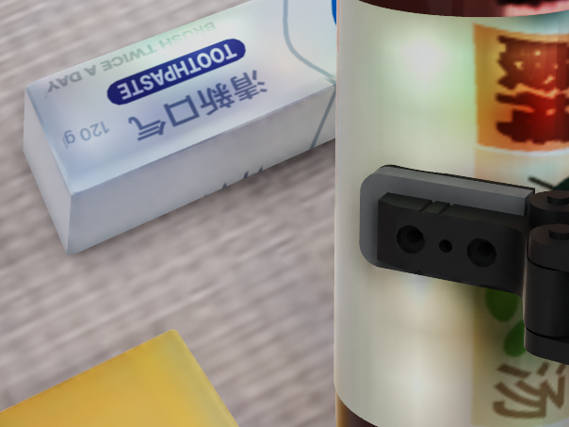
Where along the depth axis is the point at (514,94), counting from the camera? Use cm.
36.8 centimetres or so.

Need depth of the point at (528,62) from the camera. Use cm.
Roughly 36.6 centimetres.

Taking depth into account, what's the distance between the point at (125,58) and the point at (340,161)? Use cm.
I get 22.0 centimetres.

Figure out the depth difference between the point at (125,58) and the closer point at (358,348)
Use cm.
That's about 19.8 centimetres.

